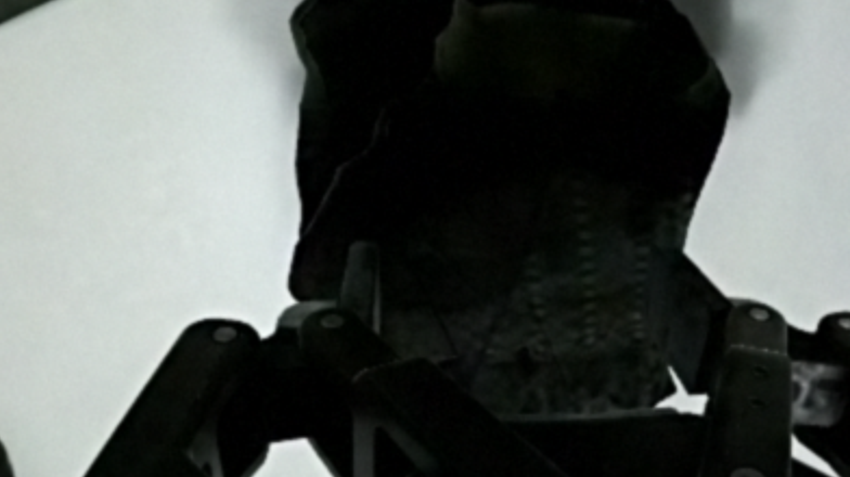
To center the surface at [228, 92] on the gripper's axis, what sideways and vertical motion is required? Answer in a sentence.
Go 8.8 centimetres to the left and 3.3 centimetres up.
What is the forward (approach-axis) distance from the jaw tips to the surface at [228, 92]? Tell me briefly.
Something like 7.0 centimetres.
